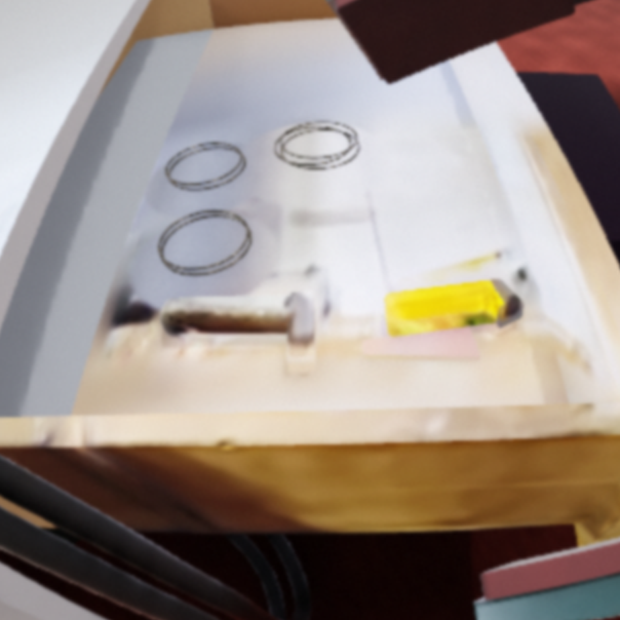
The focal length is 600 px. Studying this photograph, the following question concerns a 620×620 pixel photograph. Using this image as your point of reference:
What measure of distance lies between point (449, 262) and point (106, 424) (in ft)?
0.738

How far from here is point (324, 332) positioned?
12.55 inches

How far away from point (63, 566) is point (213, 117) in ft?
1.382

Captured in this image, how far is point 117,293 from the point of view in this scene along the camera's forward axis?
0.355 meters

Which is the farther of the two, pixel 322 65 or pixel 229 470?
pixel 322 65

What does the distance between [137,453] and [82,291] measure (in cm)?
18.9

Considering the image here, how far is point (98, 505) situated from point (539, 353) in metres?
0.231

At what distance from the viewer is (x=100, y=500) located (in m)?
0.234

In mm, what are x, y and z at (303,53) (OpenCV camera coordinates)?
(-7, -271, 590)

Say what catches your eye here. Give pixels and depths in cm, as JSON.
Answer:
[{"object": "yellow block", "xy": [498, 310], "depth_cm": 30.2}]

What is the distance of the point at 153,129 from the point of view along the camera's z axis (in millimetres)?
500

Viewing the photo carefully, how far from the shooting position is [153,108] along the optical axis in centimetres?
53.1

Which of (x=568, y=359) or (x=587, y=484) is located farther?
(x=568, y=359)

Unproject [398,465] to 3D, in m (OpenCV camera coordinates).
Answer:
(0.032, 0.054, 0.204)

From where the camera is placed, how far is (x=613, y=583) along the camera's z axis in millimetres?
49

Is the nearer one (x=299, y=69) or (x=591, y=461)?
(x=591, y=461)

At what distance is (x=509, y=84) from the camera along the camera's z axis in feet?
1.218

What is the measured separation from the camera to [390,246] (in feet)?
1.192
